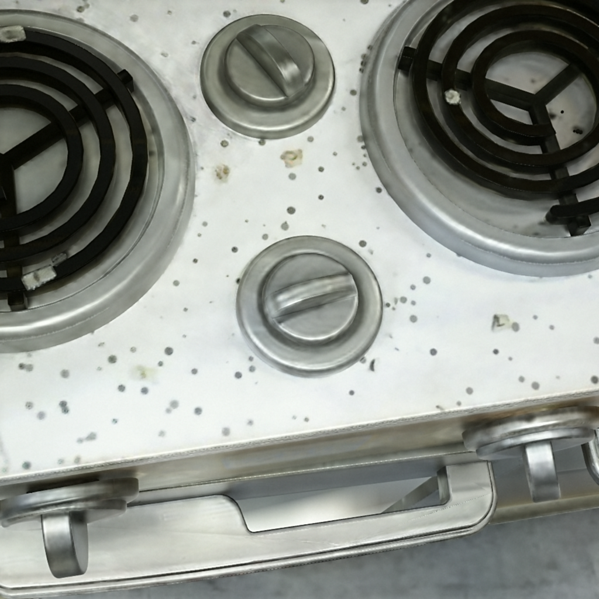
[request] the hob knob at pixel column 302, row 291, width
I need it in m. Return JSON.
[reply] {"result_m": 0.034}
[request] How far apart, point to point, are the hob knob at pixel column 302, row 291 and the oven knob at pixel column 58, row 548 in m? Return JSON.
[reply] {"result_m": 0.131}
